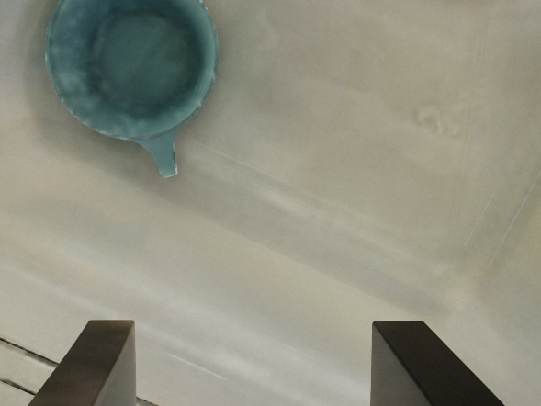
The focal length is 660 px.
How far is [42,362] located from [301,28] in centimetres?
27.5

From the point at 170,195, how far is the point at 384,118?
0.500ft

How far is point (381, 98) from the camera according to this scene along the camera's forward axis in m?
0.446

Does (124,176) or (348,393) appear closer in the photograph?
(348,393)

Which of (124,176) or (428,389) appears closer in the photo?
(428,389)

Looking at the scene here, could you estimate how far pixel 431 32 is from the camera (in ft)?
1.451

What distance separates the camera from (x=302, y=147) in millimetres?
447

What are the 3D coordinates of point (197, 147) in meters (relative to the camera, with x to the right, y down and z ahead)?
(-0.050, -0.038, 0.442)

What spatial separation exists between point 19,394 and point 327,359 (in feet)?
0.426

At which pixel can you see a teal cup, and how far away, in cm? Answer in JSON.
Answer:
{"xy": [148, 76], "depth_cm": 42.9}

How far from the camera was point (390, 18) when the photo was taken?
439 millimetres

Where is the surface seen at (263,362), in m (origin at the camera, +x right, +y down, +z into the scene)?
(-0.003, 0.065, 0.271)

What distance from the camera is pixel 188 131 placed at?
0.441 meters

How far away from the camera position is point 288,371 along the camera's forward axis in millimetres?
273

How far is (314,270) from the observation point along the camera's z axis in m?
0.422

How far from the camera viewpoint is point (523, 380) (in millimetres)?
348

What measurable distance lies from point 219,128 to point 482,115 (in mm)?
177

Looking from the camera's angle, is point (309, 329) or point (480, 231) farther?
point (480, 231)
